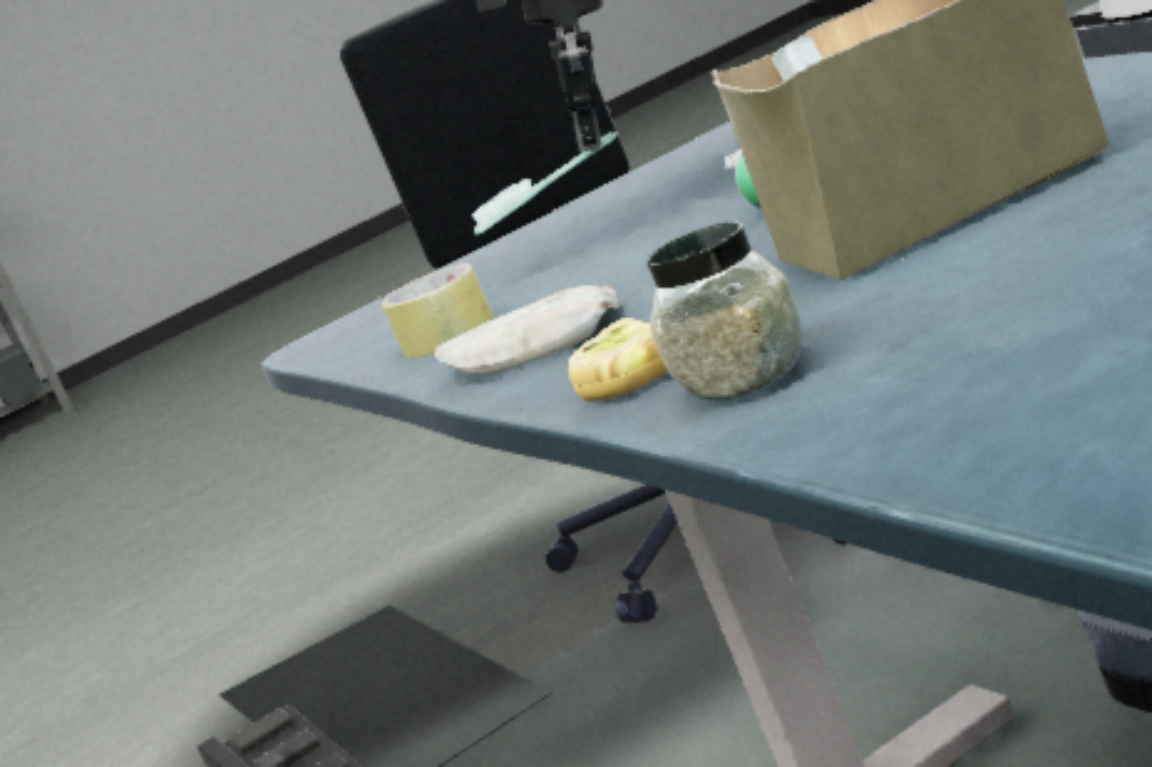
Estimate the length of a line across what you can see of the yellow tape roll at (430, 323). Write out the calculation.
Physical size ~ 8.8 cm
Opposite edges: (392, 330), (482, 290)
Apparent size = sqrt((482 - 392)**2 + (330 - 290)**2) = 98 px
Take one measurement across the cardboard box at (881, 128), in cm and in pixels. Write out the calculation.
Physical size ~ 25.4 cm
Opposite edges: (753, 185), (1077, 44)
Apparent size = sqrt((1077 - 753)**2 + (185 - 44)**2) = 353 px
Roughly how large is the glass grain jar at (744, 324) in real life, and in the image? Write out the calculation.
Physical size ~ 9.2 cm
Opposite edges: (660, 358), (796, 304)
Apparent size = sqrt((796 - 660)**2 + (358 - 304)**2) = 146 px
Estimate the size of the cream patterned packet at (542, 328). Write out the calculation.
Physical size ~ 14.5 cm
Opposite edges: (451, 367), (615, 298)
Apparent size = sqrt((615 - 451)**2 + (367 - 298)**2) = 178 px
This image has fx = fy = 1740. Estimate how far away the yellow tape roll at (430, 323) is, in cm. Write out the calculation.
Distance = focal length * physical size / apparent size = 1740 * 8.8 / 98 = 156.2 cm
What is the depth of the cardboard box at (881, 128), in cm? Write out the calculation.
Distance = focal length * physical size / apparent size = 1740 * 25.4 / 353 = 125.2 cm
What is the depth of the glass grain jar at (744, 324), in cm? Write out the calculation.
Distance = focal length * physical size / apparent size = 1740 * 9.2 / 146 = 109.6 cm
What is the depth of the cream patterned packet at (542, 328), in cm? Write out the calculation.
Distance = focal length * physical size / apparent size = 1740 * 14.5 / 178 = 141.7 cm
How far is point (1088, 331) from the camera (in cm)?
97.9
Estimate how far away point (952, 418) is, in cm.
94.0
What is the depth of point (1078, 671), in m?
2.09
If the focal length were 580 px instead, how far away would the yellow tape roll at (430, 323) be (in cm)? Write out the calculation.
Distance = focal length * physical size / apparent size = 580 * 8.8 / 98 = 52.1 cm
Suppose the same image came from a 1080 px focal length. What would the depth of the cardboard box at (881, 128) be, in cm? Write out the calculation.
Distance = focal length * physical size / apparent size = 1080 * 25.4 / 353 = 77.7 cm
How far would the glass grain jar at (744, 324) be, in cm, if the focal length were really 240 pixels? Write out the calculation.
Distance = focal length * physical size / apparent size = 240 * 9.2 / 146 = 15.1 cm
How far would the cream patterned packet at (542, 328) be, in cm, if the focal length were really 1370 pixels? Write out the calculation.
Distance = focal length * physical size / apparent size = 1370 * 14.5 / 178 = 111.6 cm
